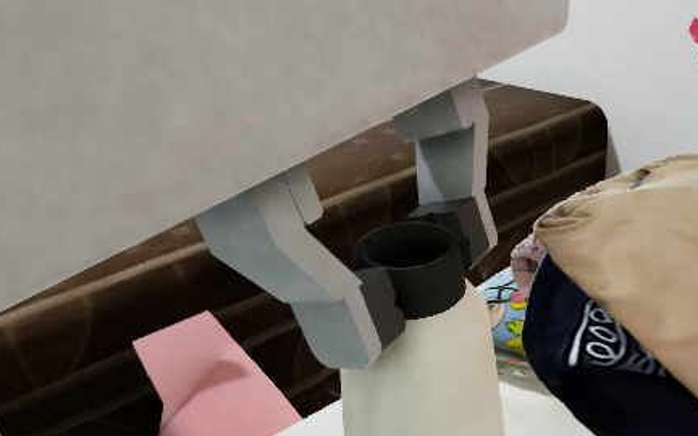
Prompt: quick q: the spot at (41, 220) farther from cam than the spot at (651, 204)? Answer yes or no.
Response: no

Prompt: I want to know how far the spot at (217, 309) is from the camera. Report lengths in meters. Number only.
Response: 1.000

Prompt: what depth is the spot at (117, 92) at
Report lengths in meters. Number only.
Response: 0.087

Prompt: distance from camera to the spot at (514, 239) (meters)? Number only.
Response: 1.322

